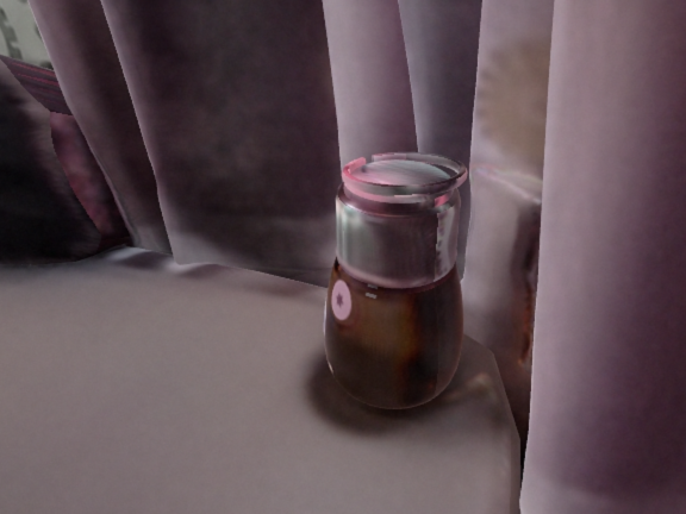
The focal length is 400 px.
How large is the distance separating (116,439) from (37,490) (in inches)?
1.45

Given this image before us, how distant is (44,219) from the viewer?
0.359 m

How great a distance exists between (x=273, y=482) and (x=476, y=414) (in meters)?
0.118

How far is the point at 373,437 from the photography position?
22.3 cm

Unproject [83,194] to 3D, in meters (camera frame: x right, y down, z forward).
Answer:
(-0.219, -0.053, 0.360)

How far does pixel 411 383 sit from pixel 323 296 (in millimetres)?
132

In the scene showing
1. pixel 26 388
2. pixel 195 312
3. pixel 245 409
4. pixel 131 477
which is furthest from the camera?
pixel 195 312

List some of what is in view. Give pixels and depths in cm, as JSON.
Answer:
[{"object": "brown bottle", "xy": [379, 350], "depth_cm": 20.3}]

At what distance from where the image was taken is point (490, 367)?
0.872ft

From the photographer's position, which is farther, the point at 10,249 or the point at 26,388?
the point at 10,249

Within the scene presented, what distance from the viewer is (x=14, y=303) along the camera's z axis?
337mm

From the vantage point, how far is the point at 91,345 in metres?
0.294

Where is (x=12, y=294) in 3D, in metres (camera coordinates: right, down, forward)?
(-0.267, 0.031, 0.348)

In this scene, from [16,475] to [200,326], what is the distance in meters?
0.123

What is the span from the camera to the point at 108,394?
0.846 ft

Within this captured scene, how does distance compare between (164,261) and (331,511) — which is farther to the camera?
(164,261)

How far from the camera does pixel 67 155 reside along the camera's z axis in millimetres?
346

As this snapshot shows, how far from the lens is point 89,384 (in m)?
0.265
